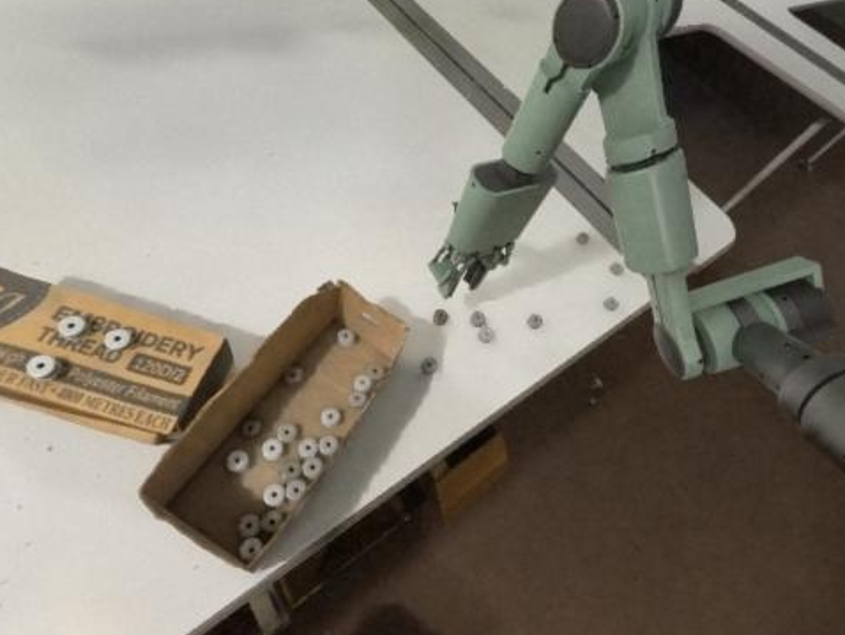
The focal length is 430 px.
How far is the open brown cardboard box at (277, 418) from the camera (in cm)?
43.3
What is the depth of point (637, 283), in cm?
78.5
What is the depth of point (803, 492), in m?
1.660
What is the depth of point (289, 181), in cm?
71.8
